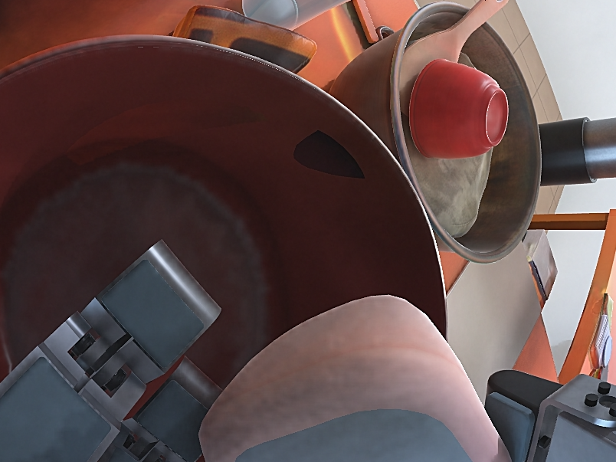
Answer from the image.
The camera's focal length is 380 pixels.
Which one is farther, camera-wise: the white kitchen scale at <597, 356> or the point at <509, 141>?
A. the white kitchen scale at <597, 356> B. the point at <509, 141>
A.
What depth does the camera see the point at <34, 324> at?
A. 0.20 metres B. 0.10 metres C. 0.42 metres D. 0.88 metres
A.
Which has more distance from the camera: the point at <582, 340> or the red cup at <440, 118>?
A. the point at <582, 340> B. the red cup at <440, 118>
A.
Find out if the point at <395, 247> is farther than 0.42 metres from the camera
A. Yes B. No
B.
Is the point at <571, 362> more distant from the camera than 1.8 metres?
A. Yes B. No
B.
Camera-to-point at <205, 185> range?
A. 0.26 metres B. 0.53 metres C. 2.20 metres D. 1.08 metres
A.
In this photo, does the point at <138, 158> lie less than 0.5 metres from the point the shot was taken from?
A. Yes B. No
A.
